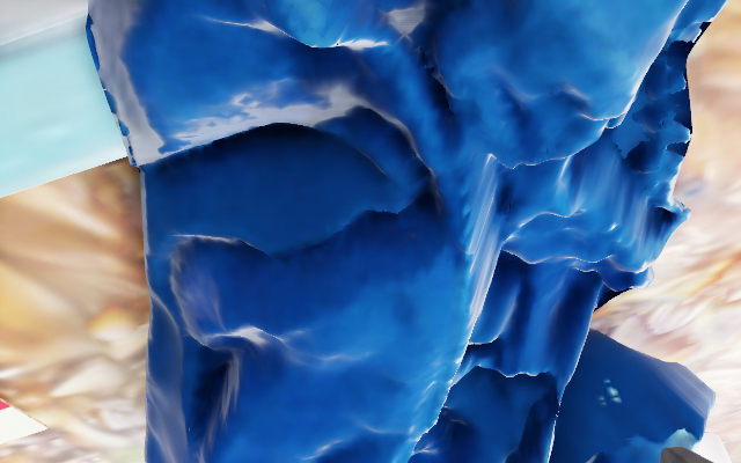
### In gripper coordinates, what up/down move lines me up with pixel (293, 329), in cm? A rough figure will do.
2 centimetres up

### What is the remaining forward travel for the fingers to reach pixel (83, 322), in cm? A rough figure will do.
7 centimetres

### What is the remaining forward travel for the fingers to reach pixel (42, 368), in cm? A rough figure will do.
7 centimetres

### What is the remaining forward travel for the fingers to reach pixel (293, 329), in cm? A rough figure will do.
2 centimetres

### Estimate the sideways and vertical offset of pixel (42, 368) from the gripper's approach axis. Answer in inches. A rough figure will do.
3 inches left; 1 inch down

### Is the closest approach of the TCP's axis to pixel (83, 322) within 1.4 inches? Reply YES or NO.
NO

